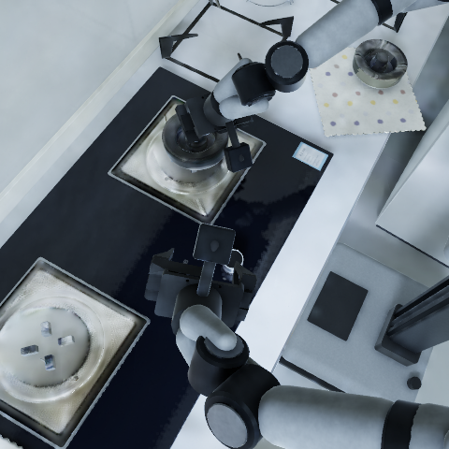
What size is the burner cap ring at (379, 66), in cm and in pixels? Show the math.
Physical size ≈ 12.2 cm
Edges: (355, 52), (403, 75)
Apparent size = √((403 - 355)² + (75 - 52)²) = 53 px
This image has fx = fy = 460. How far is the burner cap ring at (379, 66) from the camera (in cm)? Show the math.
Distance = focal length × physical size / apparent size = 460 × 12.2 / 53 = 105.9 cm
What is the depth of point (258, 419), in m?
0.418
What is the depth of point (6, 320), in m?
0.744
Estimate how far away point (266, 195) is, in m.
0.903
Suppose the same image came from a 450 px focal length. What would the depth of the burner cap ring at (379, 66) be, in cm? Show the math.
Distance = focal length × physical size / apparent size = 450 × 12.2 / 53 = 103.6 cm
